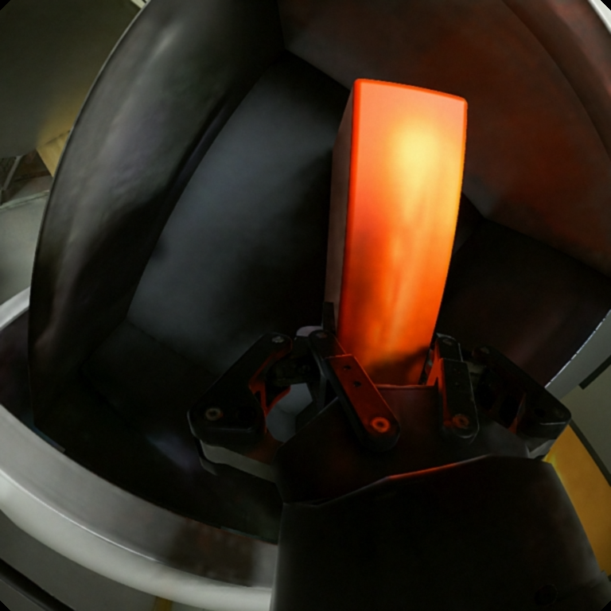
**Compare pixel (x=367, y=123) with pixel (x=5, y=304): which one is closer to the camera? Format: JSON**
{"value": "pixel (x=367, y=123)"}

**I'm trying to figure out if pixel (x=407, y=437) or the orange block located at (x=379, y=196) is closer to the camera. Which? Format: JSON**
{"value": "pixel (x=407, y=437)"}

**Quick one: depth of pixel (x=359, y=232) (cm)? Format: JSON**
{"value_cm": 10.8}

